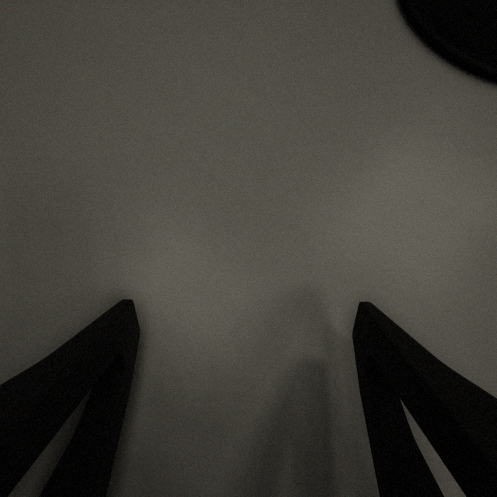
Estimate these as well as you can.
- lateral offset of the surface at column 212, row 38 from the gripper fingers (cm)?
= 1.7 to the left
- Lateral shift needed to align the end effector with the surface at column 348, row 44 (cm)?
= 4.5 to the right
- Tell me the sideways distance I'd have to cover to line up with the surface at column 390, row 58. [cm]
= 6.5 to the right
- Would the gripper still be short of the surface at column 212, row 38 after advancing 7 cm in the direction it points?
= yes
